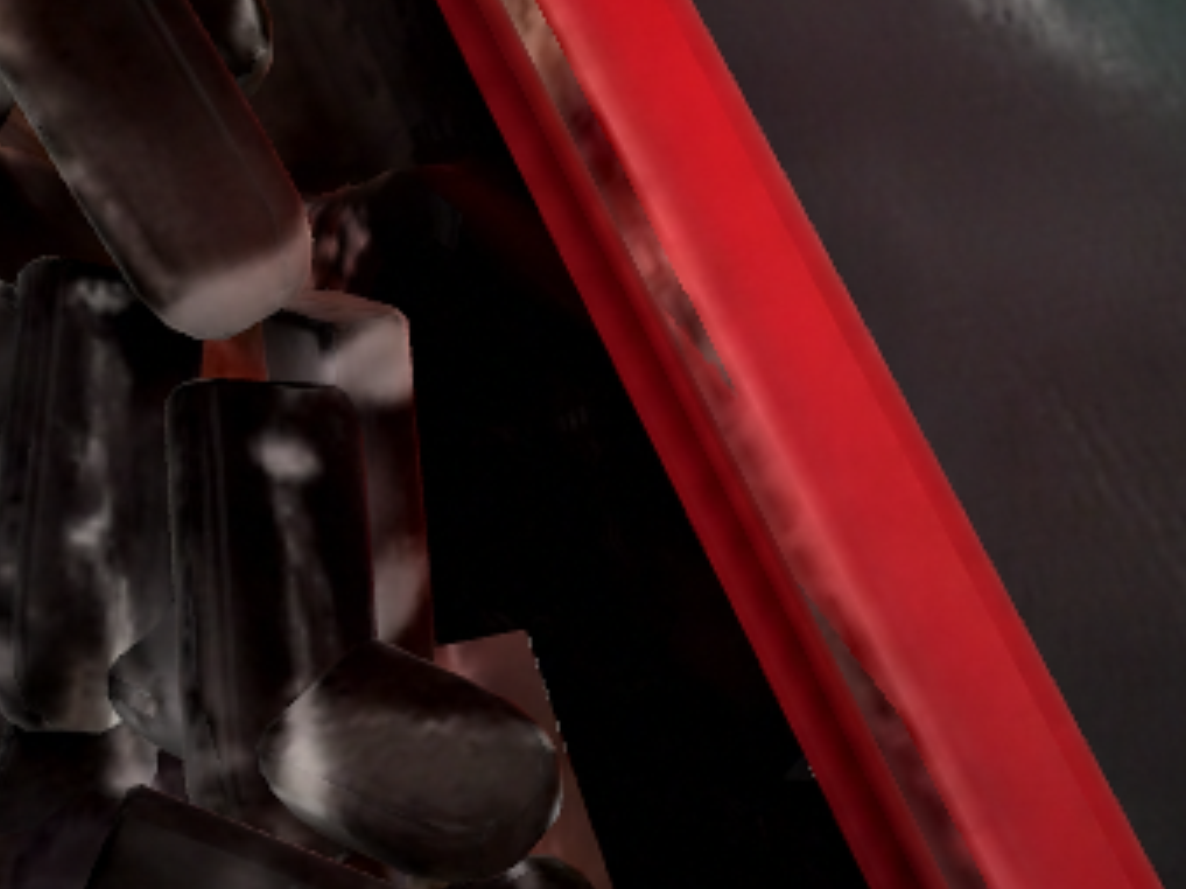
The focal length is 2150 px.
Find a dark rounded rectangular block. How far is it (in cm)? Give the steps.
Pixel: (138, 110)
Edge pixels: (49, 153), (217, 52)
Size in the image = √((217 - 49)² + (153 - 52)²) = 196 px
Actual size ≈ 1.8 cm
Depth = focal length × actual size / size in the image = 2150 × 1.8 / 196 = 19.7 cm
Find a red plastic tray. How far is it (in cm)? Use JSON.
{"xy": [757, 400], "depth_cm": 17.0}
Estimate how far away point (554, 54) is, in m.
0.18
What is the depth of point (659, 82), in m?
0.18
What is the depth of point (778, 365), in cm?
17.0
